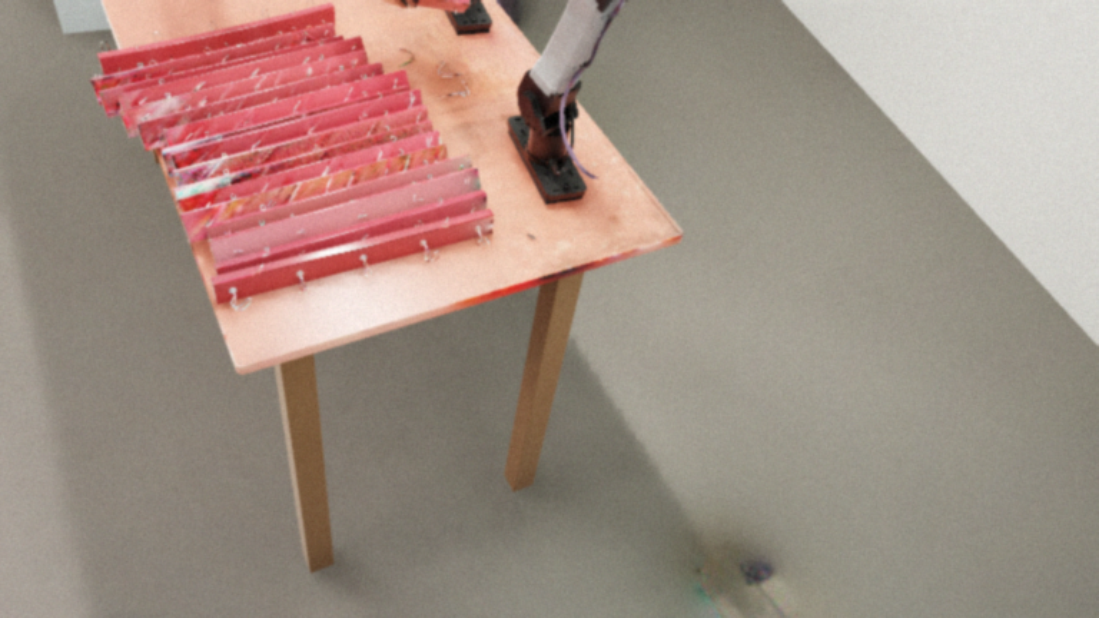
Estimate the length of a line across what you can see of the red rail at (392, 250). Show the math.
Physical size ≈ 40.7 cm
Endpoints: (214, 296), (493, 225)
Apparent size = √((493 − 214)² + (296 − 225)²) = 288 px
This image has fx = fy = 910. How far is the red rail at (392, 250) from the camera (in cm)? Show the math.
Depth = focal length × physical size ÷ apparent size = 910 × 40.7 ÷ 288 = 128.6 cm
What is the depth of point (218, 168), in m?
1.334
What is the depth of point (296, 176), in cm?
134.1
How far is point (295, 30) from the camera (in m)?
1.567
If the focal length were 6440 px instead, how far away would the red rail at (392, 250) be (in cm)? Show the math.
Depth = focal length × physical size ÷ apparent size = 6440 × 40.7 ÷ 288 = 910.1 cm
